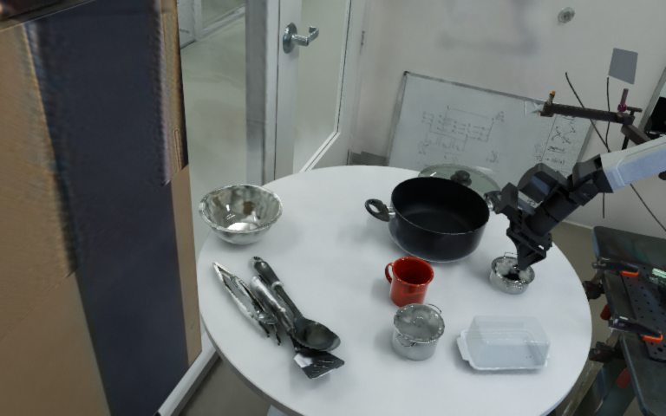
- nearer of the red mug at [404, 289] and the black cooking pot at [417, 219]: red mug
- the clear plastic container at [491, 343] major axis length (centimeters): 15.9
- nearer the camera, the slotted turner or the steel bowl: slotted turner
